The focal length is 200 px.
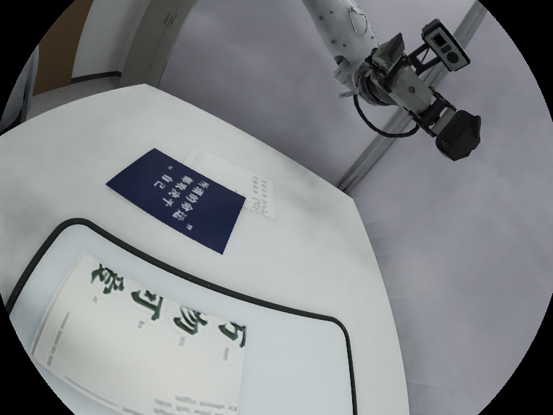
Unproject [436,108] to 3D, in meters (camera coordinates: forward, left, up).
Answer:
(0.153, -0.181, 0.112)

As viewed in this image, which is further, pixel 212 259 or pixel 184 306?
pixel 212 259

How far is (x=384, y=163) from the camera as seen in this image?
45.3 centimetres

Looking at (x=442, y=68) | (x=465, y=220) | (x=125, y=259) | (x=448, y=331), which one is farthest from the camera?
(x=442, y=68)

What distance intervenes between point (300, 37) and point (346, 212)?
1.419ft

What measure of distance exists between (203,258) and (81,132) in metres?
0.244

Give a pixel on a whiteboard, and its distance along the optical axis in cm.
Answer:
(281,370), 12.0 cm

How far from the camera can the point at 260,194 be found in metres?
0.284

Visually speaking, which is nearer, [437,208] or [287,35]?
[437,208]

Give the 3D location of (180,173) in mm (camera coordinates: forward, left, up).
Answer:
(218, 115, 41)

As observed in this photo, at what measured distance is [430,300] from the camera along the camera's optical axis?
7.97 inches

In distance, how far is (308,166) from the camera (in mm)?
552

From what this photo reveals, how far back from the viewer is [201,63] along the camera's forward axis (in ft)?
1.310

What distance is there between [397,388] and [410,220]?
0.920 feet

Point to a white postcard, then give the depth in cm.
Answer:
(135,360), 7.4 cm

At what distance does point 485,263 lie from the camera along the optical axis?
5.78 inches

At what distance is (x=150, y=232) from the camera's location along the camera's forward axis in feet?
0.497

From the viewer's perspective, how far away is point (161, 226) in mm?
162

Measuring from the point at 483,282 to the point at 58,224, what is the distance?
0.451m
